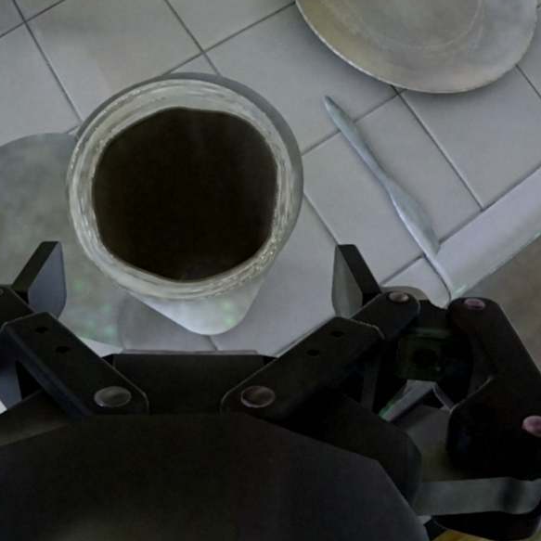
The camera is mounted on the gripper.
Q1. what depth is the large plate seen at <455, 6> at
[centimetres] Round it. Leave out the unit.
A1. 46

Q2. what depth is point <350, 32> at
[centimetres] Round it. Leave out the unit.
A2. 44

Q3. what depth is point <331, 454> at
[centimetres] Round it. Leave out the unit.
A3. 7

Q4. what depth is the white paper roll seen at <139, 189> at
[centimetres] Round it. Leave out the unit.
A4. 20

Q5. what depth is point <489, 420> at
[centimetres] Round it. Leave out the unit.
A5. 11

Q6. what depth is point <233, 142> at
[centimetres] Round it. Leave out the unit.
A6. 17

